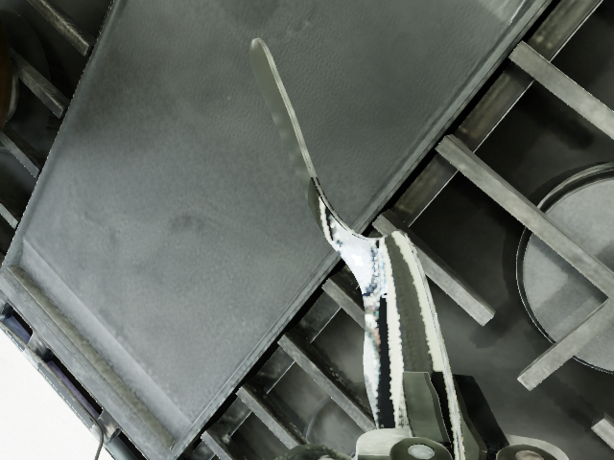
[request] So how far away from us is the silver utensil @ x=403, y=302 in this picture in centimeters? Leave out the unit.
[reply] 18.2
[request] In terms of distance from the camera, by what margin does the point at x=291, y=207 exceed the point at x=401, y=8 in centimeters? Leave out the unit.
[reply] 6.4
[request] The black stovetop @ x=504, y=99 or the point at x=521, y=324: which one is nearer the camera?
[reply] black stovetop @ x=504, y=99
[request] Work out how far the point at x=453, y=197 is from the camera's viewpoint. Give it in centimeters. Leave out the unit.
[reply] 39.5
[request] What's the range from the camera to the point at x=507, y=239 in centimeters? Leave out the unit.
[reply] 38.5
